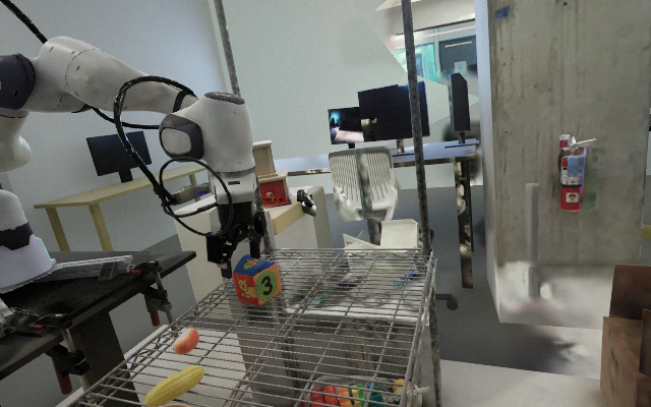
Of the yellow corn located at (x=190, y=373) and the colourful cube located at (x=259, y=282), which one is farther from the camera? Return JSON.
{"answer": "colourful cube"}
Distance from camera to the point at (x=155, y=303): does it exceed 130cm? Return JSON.
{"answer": false}
The yellow corn located at (x=190, y=373) and the point at (x=96, y=60): distance (cm)? Return JSON.
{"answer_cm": 60.4}
dist the point at (x=54, y=269) to the colourful cube located at (x=259, y=282) (cm)? Return JSON.
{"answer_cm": 65.3}
Is the point at (x=416, y=164) more than 140cm from where the picture was taken? Return JSON.
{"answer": false}
